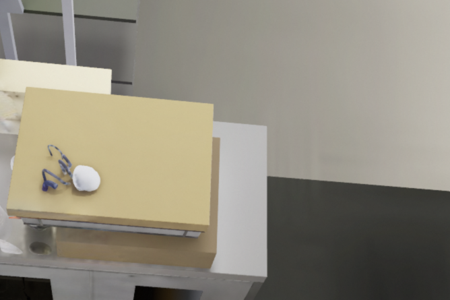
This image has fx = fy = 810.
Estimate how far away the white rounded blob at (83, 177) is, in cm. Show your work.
True size ~ 6.6 cm
Edge pixels: (72, 177), (100, 179)
Apparent size = sqrt((100 - 72)**2 + (179 - 177)**2) = 28 px
Distance = focal length * true size / apparent size = 810 * 6.6 / 28 = 190.9 cm
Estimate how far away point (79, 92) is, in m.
2.027
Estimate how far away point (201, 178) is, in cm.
195.2
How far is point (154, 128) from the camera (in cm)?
200.2
